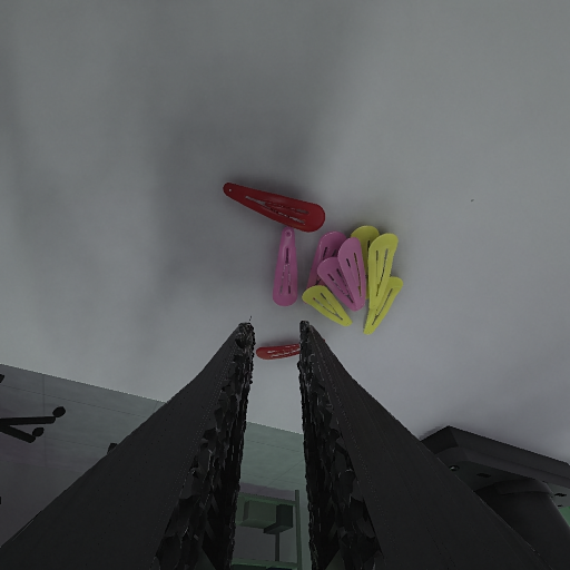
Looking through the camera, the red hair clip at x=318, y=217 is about 112 millimeters away.
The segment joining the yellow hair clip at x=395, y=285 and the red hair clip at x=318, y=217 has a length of 55 millimeters.
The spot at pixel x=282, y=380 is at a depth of 187 millimeters.
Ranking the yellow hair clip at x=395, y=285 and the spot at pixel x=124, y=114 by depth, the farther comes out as the yellow hair clip at x=395, y=285.
